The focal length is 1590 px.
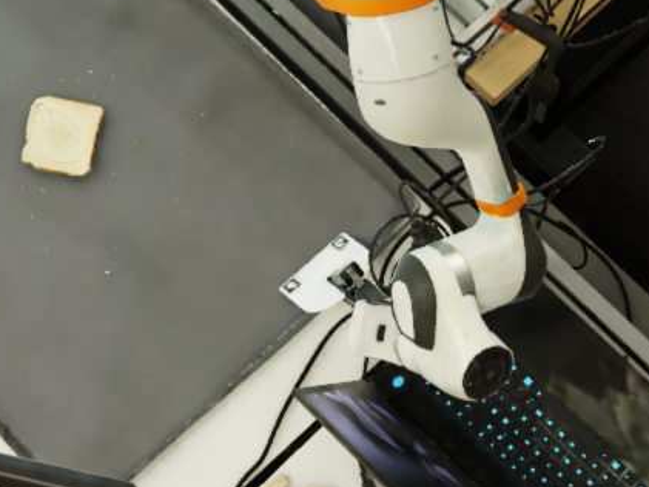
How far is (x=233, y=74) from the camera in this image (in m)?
2.223

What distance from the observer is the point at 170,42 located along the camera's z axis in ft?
7.358

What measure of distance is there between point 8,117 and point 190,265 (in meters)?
0.340

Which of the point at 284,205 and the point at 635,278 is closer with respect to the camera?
the point at 284,205

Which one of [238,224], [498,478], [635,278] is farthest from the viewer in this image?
[635,278]

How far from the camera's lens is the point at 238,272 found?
2.127 m

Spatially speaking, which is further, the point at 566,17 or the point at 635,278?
the point at 635,278

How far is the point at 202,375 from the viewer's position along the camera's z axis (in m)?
2.082

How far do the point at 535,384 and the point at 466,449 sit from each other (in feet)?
0.406

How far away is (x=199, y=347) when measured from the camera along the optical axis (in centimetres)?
209.5

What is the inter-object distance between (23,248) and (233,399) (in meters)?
0.357

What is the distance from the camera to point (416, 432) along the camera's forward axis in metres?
2.009

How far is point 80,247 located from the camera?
2147 mm

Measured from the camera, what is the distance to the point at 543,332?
205.5 centimetres

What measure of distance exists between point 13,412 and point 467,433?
1.944 feet

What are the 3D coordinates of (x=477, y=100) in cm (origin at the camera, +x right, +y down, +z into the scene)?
(16.7, -15.6, 172.9)

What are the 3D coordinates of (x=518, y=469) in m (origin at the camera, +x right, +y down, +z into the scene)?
(0.245, 0.285, 1.997)
